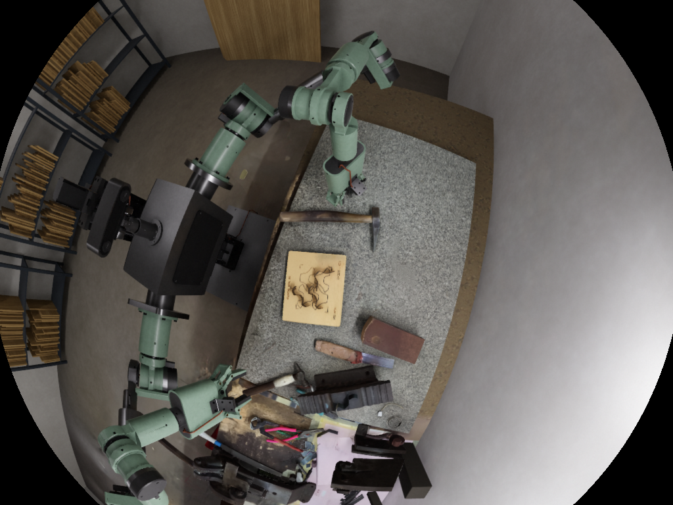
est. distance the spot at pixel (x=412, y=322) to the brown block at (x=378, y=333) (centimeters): 12.8
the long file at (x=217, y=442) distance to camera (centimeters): 60.8
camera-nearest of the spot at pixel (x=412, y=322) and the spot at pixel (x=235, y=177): spot at pixel (x=412, y=322)
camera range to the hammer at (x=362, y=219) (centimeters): 68.0
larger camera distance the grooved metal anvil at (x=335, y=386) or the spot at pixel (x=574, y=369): grooved metal anvil at (x=335, y=386)
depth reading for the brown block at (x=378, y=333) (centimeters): 58.8
